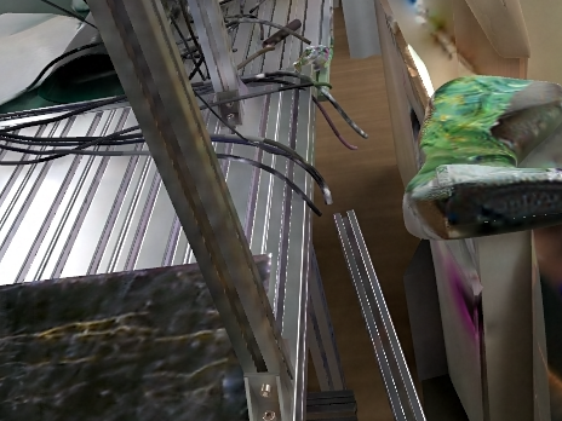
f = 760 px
Prompt: How far is the green cloth at (465, 139) from where the picture was taken? (in centimeters)
Response: 110.9 cm

Prompt: Compute the depth of the spot at pixel (239, 270) in camera coordinates. (in centimeters)
Response: 51.4 cm

Prompt: Tell me the distance between the green cloth at (465, 139) and the spot at pixel (239, 270). (in centimeters)
Response: 68.1 cm

Prompt: Looking at this photo, what's the depth of the spot at pixel (319, 163)? (in centimeters)
Response: 221.6 cm

Prompt: The spot at pixel (185, 319) or the spot at pixel (470, 396), farther from camera?
Response: The spot at pixel (470, 396)

